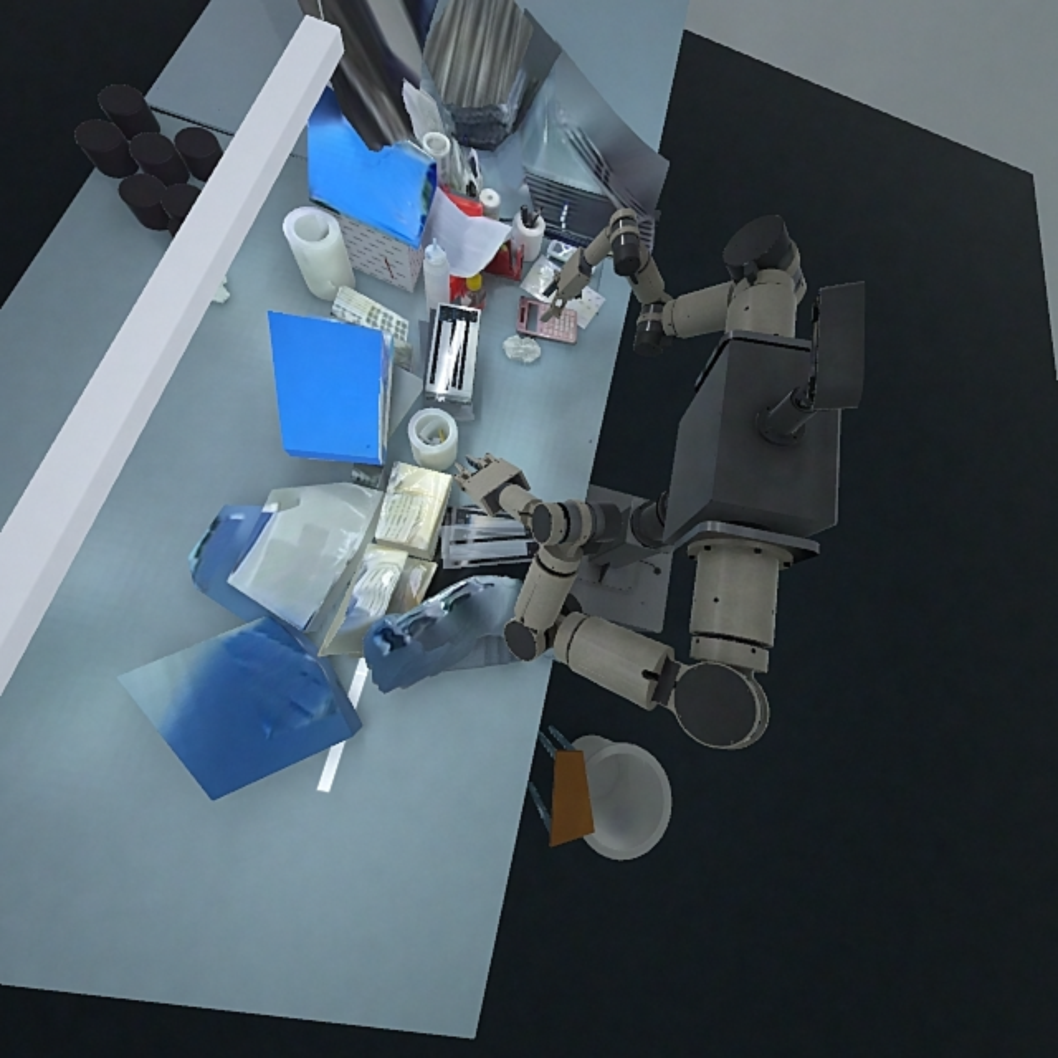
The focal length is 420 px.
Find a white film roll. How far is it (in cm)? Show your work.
Position in the image: (428, 458)
Endpoints: (409, 439), (457, 439)
Span in the image = 457 - 409 = 48 px
Real span: about 10.7 cm
Depth = focal length * real span / span in the image = 420 * 10.7 / 48 = 93.6 cm
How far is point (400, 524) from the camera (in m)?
0.93
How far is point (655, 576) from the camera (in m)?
1.61
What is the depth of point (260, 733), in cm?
78.4
